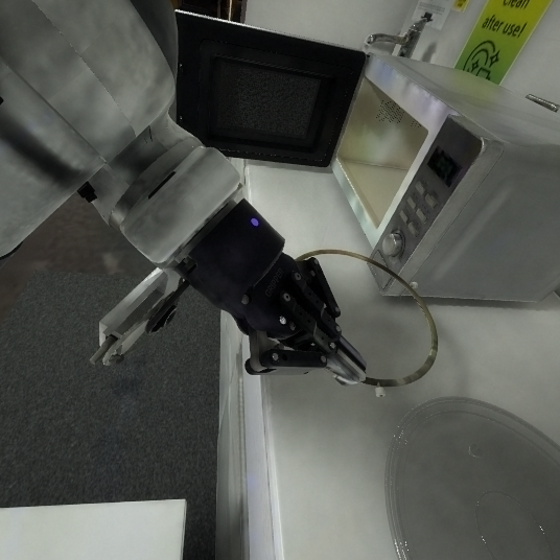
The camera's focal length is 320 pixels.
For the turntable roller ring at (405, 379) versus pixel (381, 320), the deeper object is pixel (381, 320).
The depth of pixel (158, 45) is 12 cm.
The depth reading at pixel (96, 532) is 36 cm.
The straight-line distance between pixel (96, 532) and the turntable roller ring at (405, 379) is 38 cm.
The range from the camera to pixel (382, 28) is 117 cm.
